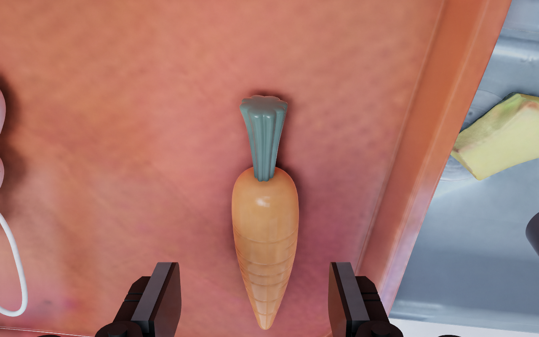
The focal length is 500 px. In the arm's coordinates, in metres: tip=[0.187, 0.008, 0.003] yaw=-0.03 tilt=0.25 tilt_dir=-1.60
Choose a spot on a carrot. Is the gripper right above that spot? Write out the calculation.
Carrot: at (254, 234)
Spot straight below the gripper: (256, 222)
Offset right in the image ≈ -0.001 m
Offset up in the image ≈ -0.007 m
Image right, in the arm's axes = (cos(yaw), sin(yaw)) = (cos(-0.03), sin(-0.03)) = (1.000, -0.030)
Image up, in the arm's axes = (-sin(yaw), cos(yaw)) = (0.030, 1.000)
Move = offset right × image right + offset up × image up = -0.001 × (1.000, -0.030) + (-0.007) × (0.030, 1.000) = (-0.001, -0.007) m
Goal = tip + move = (0.187, 0.008) + (-0.001, -0.007) = (0.186, 0.001) m
Distance to move = √((-0.001)² + (-0.007)²) = 0.007 m
Lined up (within 0.02 m)? 0.007 < 0.02, so yes
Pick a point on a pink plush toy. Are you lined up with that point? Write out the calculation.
Pink plush toy: at (16, 314)
Spot straight below the gripper: (256, 222)
Offset right in the image ≈ -0.106 m
Offset up in the image ≈ -0.042 m
Image right, in the arm's axes = (cos(yaw), sin(yaw)) = (cos(-0.03), sin(-0.03)) = (1.000, -0.030)
Image up, in the arm's axes = (-sin(yaw), cos(yaw)) = (0.030, 1.000)
Move = offset right × image right + offset up × image up = -0.106 × (1.000, -0.030) + (-0.042) × (0.030, 1.000) = (-0.107, -0.039) m
Goal = tip + move = (0.187, 0.008) + (-0.107, -0.039) = (0.080, -0.031) m
Distance to move = √((-0.107)² + (-0.039)²) = 0.114 m
Lined up (within 0.02 m)? 0.114 ≥ 0.02, so no
